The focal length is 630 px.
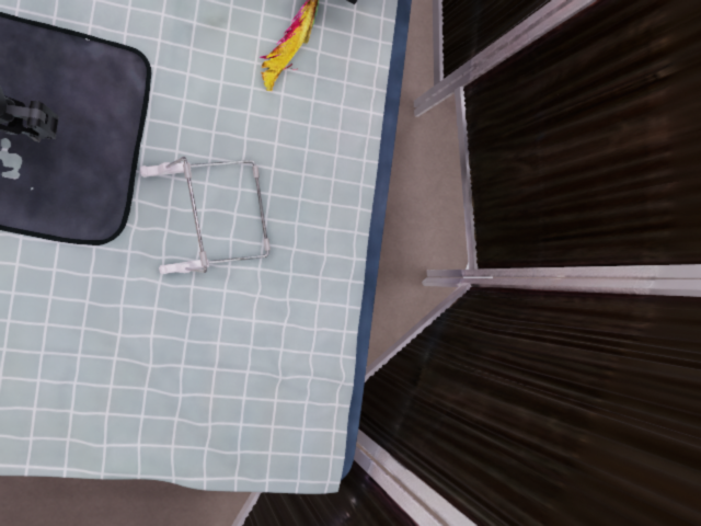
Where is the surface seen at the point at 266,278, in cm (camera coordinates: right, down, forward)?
(-12.6, 2.4, 94.0)

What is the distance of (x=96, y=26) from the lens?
34.72 inches

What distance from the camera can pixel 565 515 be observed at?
0.706 meters

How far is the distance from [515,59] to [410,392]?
719mm

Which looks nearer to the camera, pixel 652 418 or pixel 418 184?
pixel 652 418

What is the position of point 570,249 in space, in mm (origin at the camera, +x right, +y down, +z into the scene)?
(416, -26, 1188)

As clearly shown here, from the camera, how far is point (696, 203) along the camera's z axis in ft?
2.940

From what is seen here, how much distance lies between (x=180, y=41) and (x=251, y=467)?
2.075 feet

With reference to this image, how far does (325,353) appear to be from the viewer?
960 mm

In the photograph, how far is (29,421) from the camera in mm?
851

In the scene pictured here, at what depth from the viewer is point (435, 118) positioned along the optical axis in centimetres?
182.5

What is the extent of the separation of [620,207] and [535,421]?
39.4cm

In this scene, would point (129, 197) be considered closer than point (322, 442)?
Yes

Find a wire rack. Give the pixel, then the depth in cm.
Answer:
[180, 167], 89.7 cm

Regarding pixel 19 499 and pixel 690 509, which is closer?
pixel 690 509

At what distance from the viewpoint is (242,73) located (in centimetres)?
93.6

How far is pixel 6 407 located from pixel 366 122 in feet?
2.151

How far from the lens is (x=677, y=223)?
0.930m
